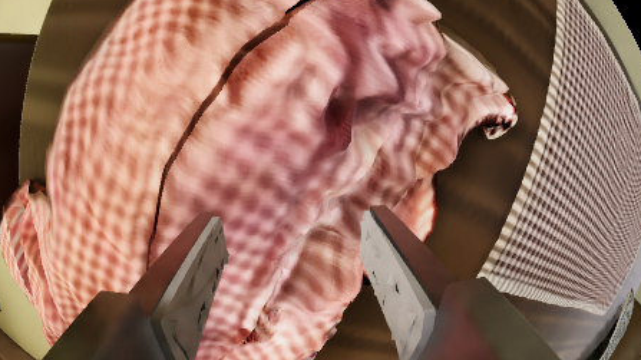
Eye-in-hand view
Centering the tool tip on the red checked towel at x=73, y=225 calls for a sideways translation of 105 millimeters to the left.
Measured left/right from the fingertips, the checked towel at x=575, y=254 sits 303 millimeters to the right.
The Euclidean distance from the gripper fingertips to the point at x=442, y=86 is 104 millimeters.
